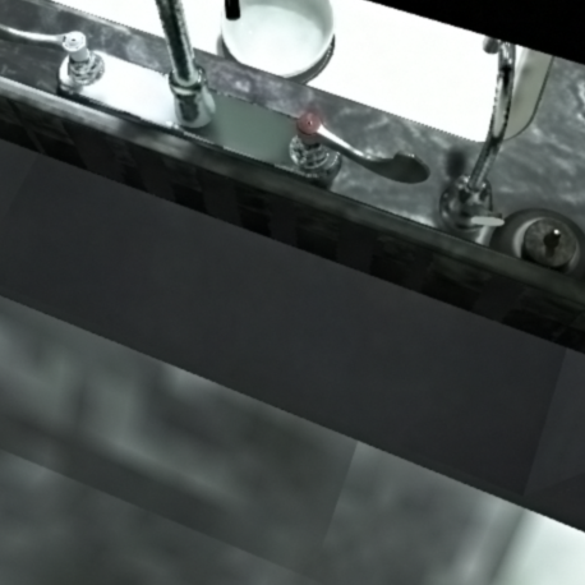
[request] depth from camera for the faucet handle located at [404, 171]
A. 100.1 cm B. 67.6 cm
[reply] B
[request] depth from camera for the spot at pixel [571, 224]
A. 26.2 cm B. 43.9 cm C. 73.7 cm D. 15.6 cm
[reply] C
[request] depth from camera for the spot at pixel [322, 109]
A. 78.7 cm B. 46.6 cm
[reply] A
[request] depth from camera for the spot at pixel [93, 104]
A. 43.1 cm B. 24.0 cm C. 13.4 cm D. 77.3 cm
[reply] D
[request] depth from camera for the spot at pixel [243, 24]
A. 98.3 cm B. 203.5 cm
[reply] A
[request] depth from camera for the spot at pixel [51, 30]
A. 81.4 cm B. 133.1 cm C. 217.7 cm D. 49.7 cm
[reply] A
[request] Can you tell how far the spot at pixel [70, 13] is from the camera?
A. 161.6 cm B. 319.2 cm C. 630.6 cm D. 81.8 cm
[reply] D
